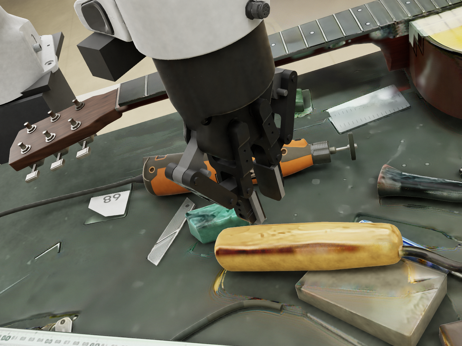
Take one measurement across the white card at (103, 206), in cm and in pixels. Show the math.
Actual size: about 4.7 cm
Edges: (90, 209), (127, 202)
Size in the image = sqrt((127 - 90)^2 + (209 - 202)^2) = 38 px
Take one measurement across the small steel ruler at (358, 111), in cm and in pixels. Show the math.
Actual size: about 8.9 cm
Edges: (333, 121), (402, 95)
Size in the image = sqrt((402 - 333)^2 + (121 - 95)^2) = 74 px
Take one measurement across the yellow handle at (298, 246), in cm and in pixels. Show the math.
Actual size: about 17.9 cm
Edges: (214, 246), (422, 247)
Size in the image = sqrt((422 - 214)^2 + (247 - 246)^2) = 208 px
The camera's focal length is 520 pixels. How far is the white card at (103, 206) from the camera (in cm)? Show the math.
Distance = focal length * actual size / size in the image = 520 * 4.7 / 38 = 64.3 cm
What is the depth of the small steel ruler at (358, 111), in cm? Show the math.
Distance = focal length * actual size / size in the image = 520 * 8.9 / 74 = 62.5 cm
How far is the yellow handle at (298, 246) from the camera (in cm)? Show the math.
Distance = focal length * actual size / size in the image = 520 * 17.9 / 208 = 44.8 cm
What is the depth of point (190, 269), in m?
0.520
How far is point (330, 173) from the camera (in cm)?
56.6
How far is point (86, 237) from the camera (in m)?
0.594
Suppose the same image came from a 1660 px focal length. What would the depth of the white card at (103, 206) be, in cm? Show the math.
Distance = focal length * actual size / size in the image = 1660 * 4.7 / 38 = 205.3 cm
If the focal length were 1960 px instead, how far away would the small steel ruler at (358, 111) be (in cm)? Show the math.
Distance = focal length * actual size / size in the image = 1960 * 8.9 / 74 = 235.7 cm
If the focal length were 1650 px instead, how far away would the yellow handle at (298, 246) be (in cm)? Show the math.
Distance = focal length * actual size / size in the image = 1650 * 17.9 / 208 = 142.0 cm
